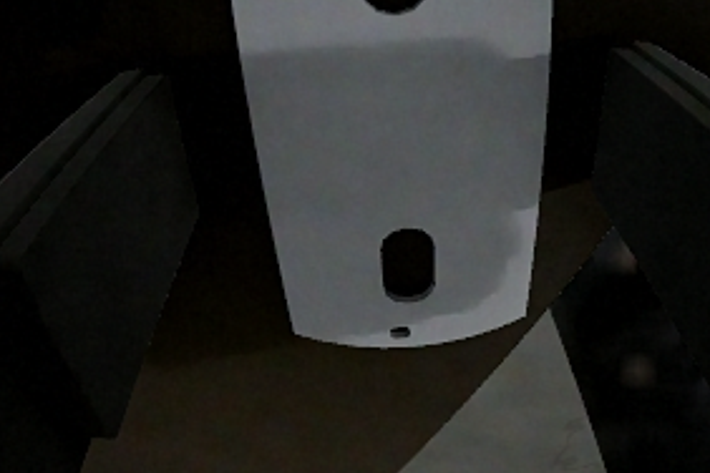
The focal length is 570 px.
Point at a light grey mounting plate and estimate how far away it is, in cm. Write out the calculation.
Pixel: (464, 81)
Edges: (244, 76), (548, 76)
Span in the image = 548 − 244 = 304 px
Actual span ≈ 4.2 cm
Distance from the camera = focal length × actual span ÷ span in the image = 570 × 4.2 ÷ 304 = 7.9 cm
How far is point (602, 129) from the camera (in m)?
0.075
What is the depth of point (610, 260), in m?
0.431
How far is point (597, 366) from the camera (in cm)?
39.4
